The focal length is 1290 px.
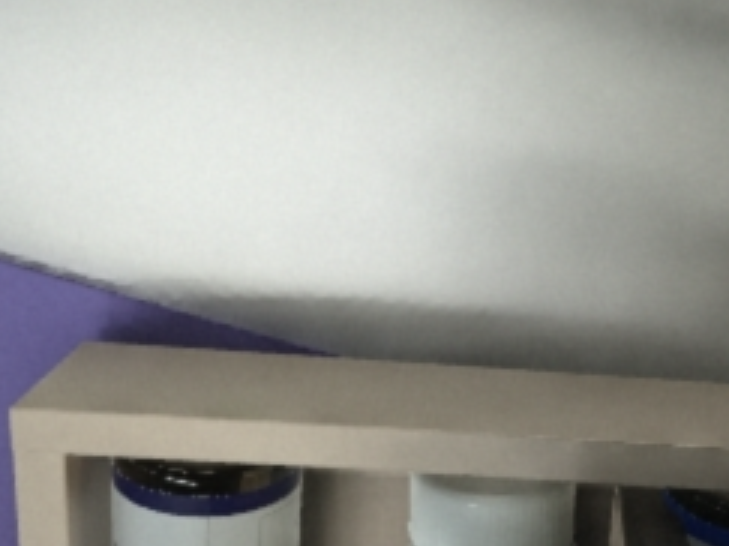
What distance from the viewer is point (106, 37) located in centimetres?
17.2

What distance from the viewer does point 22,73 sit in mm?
175

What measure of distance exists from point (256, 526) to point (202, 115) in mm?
54

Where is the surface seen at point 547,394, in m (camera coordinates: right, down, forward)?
(0.023, 0.016, 0.164)

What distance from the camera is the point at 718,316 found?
0.566ft

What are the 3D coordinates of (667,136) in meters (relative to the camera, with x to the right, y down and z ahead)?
(0.039, -0.018, 0.166)

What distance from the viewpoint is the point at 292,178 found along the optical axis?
174mm

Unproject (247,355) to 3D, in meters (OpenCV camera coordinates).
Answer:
(-0.015, 0.011, 0.176)

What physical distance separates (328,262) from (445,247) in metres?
0.016

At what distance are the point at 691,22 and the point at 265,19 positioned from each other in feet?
0.179

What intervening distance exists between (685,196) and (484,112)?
0.095 ft

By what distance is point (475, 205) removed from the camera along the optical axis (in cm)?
17.2

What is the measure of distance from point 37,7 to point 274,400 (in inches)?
2.35

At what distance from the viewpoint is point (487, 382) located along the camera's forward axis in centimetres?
16.8

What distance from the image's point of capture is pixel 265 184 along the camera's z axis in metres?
0.175

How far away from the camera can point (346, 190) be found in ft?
0.571

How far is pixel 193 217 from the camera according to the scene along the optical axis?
0.584 feet

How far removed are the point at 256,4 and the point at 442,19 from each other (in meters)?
0.024
